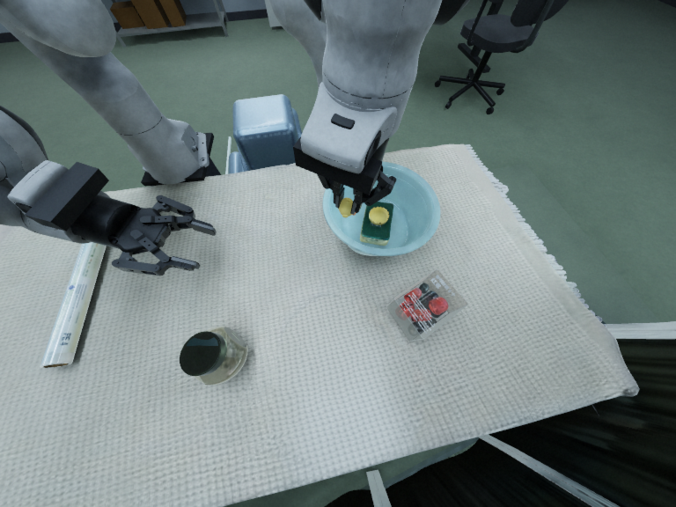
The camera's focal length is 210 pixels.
Question: Could you tell me how far apart the glass jar near (233, 348) and the clear plastic box near (413, 308) really are? Answer in a sentence.
Answer: As the crow flies, the glass jar near (233, 348) to the clear plastic box near (413, 308) is 319 millimetres.

Question: Measure how far pixel (169, 396) and pixel (238, 292) are from each other. Answer in a sentence.
Answer: The estimated distance from pixel (238, 292) to pixel (169, 396) is 214 millimetres.

Question: Which one is deeper in the image, the glass jar near (233, 348) or pixel (26, 281)? Answer in a sentence.
Answer: Of pixel (26, 281) and the glass jar near (233, 348), the one farther from the camera is pixel (26, 281).

Question: Is it the case that pixel (238, 292) is closer to the camera than the clear plastic box near (413, 308)? (Y/N)
Answer: N.

Question: Estimate how far from the lens pixel (574, 431) is. Answer in a sentence.
Answer: Pixel (574, 431) has a depth from the camera of 549 millimetres.

Question: Tell me the distance from the camera to pixel (25, 495). Answer in a sentence.
Answer: Seen from the camera, pixel (25, 495) lies at a depth of 337 millimetres.

